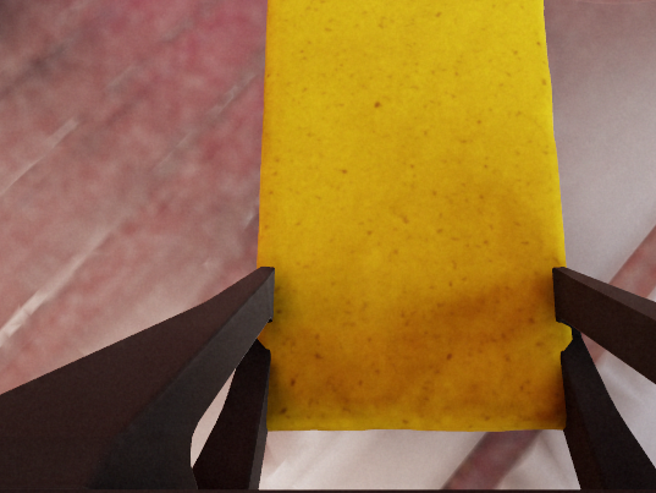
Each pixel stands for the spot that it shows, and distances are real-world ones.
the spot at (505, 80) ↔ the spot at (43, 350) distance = 172 millimetres
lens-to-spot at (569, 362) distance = 102 millimetres
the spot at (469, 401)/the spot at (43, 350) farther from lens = the spot at (43, 350)
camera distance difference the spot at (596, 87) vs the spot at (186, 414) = 135 millimetres
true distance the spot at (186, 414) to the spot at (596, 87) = 205 millimetres
